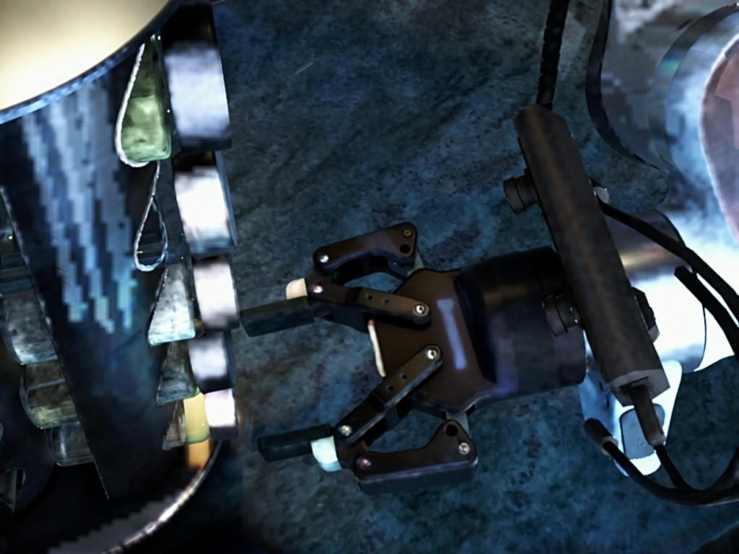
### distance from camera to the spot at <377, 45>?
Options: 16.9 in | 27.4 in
27.4 in

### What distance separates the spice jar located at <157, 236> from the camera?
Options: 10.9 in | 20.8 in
10.9 in

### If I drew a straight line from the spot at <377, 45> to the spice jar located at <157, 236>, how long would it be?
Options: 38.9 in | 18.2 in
18.2 in

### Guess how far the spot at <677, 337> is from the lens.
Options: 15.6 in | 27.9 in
15.6 in

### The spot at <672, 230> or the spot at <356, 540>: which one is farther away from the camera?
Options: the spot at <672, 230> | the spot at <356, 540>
the spot at <356, 540>

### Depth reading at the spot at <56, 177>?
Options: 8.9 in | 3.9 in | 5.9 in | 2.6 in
8.9 in

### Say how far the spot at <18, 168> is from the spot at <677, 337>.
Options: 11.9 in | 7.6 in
11.9 in

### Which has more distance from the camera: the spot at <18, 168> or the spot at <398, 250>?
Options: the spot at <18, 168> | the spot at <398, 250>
the spot at <398, 250>

